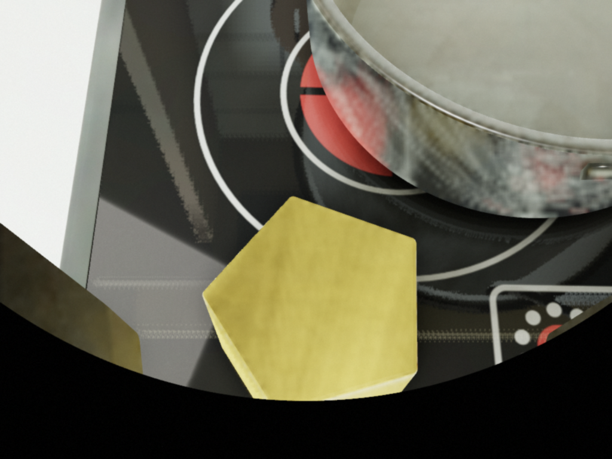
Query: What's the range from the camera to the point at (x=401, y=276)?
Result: Approx. 5.1 inches
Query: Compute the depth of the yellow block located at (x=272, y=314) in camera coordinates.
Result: Approx. 5.0 inches
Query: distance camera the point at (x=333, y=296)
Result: Approx. 5.1 inches
